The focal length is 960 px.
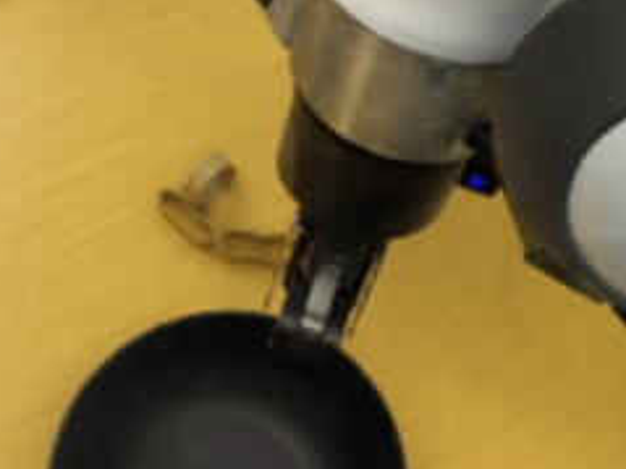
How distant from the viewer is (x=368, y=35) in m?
0.304

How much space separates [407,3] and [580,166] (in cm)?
11.0

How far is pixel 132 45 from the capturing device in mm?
643

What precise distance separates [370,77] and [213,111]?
13.01 inches

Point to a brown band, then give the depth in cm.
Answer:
[213, 184], 60.5 cm

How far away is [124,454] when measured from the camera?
518mm

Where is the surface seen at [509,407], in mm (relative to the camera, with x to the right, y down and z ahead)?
(119, 104, 577)

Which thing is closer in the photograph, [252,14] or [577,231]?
[577,231]

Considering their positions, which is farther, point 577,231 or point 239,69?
point 239,69

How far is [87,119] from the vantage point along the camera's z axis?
61.3 cm

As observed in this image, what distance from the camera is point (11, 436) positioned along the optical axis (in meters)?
0.522

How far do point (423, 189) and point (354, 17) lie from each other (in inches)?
3.32

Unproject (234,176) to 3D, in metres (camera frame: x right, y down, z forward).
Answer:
(-0.048, -0.036, 0.597)

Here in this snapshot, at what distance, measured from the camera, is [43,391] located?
53.4 centimetres

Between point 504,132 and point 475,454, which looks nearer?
point 504,132

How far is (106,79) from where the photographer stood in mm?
628

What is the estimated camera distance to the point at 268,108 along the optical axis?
0.640 metres
